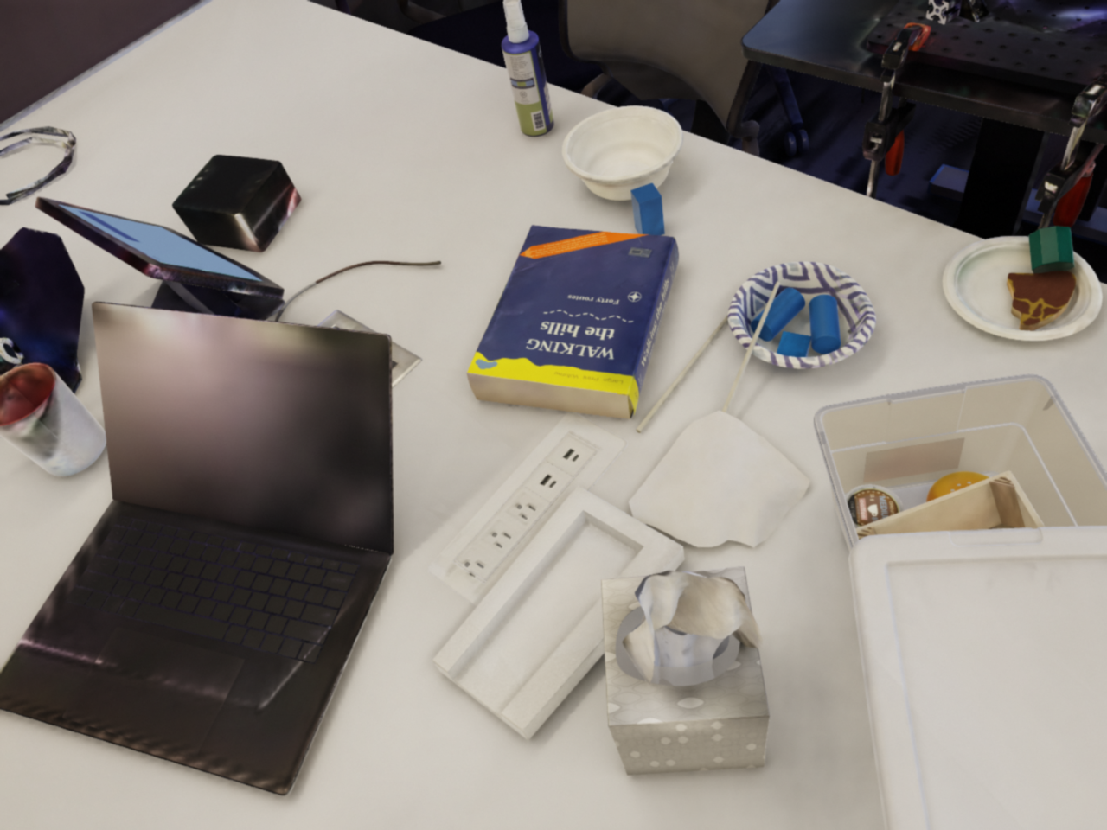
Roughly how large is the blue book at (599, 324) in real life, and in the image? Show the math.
True size ≈ 18.7 cm
Endpoints: (500, 296), (655, 341)
Size in pixels = √((655 - 500)² + (341 - 296)²) = 161 px
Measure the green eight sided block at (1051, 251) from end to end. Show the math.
True size ≈ 4.7 cm
Endpoints: (1049, 227), (1053, 271)
Size in pixels = √((1053 - 1049)² + (271 - 227)²) = 44 px
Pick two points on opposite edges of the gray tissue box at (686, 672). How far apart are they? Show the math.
True size ≈ 11.0 cm
Endpoints: (605, 677), (761, 668)
Size in pixels = √((761 - 605)² + (677 - 668)²) = 156 px
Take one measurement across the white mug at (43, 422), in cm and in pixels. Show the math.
True size ≈ 13.3 cm
Endpoints: (2, 374), (83, 469)
Size in pixels = √((83 - 2)² + (469 - 374)²) = 125 px
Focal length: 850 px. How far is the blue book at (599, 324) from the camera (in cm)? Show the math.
Depth = focal length × true size / size in pixels = 850 × 18.7 / 161 = 98.7 cm
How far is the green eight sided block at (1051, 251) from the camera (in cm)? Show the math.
Depth = focal length × true size / size in pixels = 850 × 4.7 / 44 = 90.8 cm
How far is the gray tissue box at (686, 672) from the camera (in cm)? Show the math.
Depth = focal length × true size / size in pixels = 850 × 11.0 / 156 = 59.9 cm
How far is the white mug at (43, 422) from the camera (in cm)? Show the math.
Depth = focal length × true size / size in pixels = 850 × 13.3 / 125 = 90.4 cm
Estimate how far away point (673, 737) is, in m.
0.61
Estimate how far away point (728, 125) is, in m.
1.36
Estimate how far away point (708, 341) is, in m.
0.94
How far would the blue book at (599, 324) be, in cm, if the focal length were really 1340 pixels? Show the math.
Depth = focal length × true size / size in pixels = 1340 × 18.7 / 161 = 155.6 cm
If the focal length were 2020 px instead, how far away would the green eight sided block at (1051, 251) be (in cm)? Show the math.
Depth = focal length × true size / size in pixels = 2020 × 4.7 / 44 = 215.8 cm
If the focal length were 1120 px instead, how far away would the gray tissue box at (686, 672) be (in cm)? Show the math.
Depth = focal length × true size / size in pixels = 1120 × 11.0 / 156 = 79.0 cm
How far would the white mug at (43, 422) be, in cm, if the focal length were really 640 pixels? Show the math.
Depth = focal length × true size / size in pixels = 640 × 13.3 / 125 = 68.1 cm
